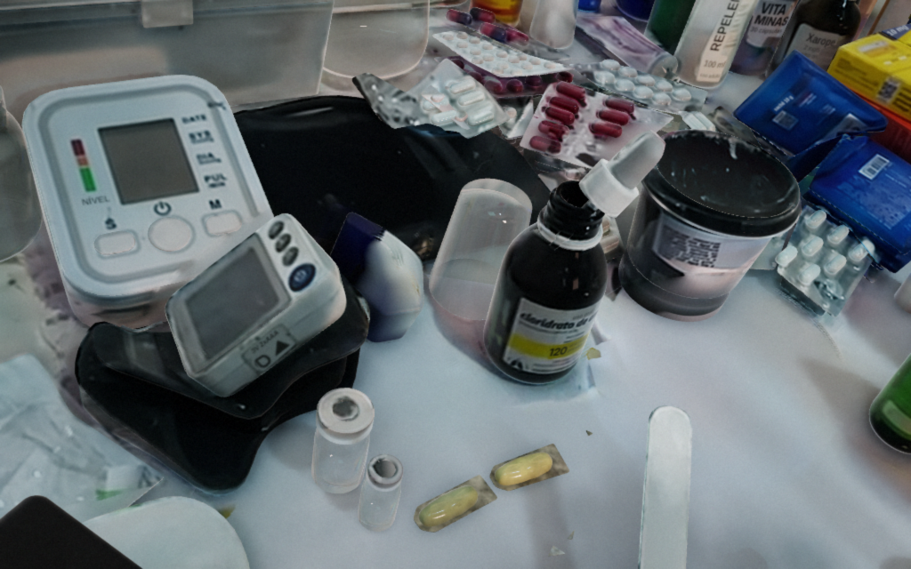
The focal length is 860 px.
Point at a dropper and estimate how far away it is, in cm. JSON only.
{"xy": [641, 156], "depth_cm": 35.0}
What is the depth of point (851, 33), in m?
0.662
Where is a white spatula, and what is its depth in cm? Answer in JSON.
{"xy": [665, 433], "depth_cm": 32.4}
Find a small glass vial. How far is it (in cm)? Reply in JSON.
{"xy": [349, 460], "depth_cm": 35.1}
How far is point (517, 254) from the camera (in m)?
0.394
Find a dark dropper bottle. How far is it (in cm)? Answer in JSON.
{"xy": [555, 329], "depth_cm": 39.8}
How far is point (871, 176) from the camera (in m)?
0.561
